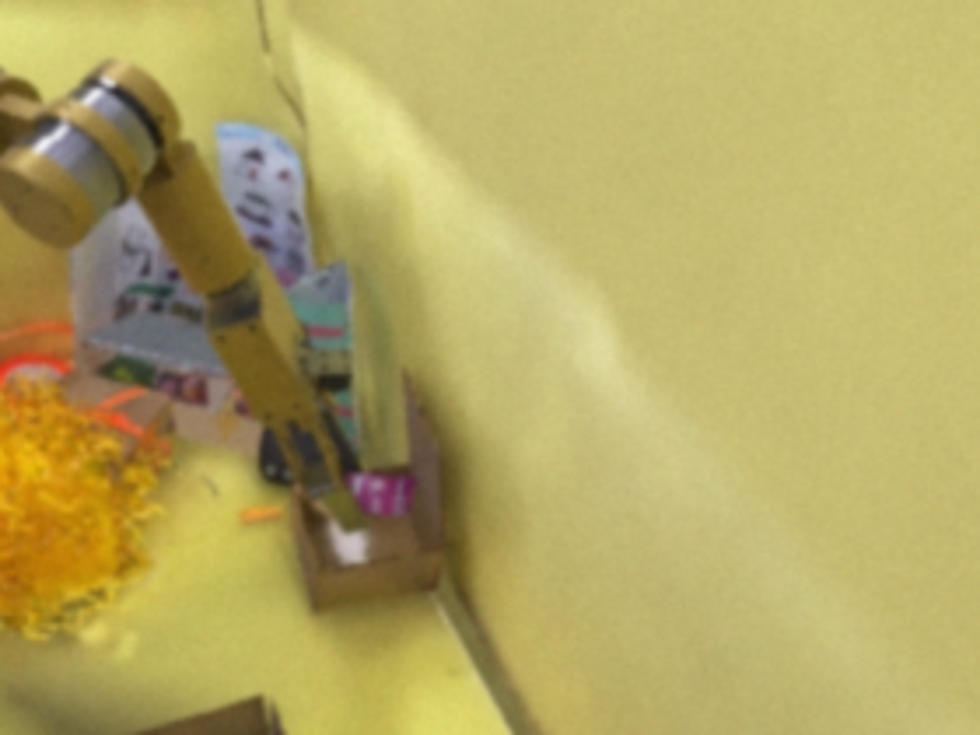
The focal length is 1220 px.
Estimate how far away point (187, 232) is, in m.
0.779
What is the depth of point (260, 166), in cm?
115.9
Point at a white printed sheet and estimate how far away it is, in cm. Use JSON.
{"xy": [246, 169], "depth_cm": 116.4}
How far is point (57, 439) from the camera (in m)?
1.027
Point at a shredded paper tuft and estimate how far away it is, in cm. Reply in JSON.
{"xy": [43, 432], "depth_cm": 105.0}
